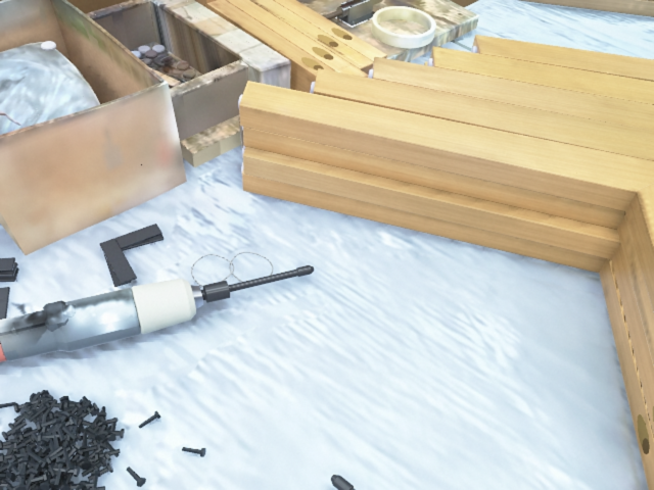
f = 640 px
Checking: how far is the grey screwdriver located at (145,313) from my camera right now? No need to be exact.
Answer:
0.55 meters
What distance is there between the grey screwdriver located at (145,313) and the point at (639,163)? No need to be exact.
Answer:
0.48 meters
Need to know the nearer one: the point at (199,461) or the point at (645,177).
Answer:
The point at (199,461)
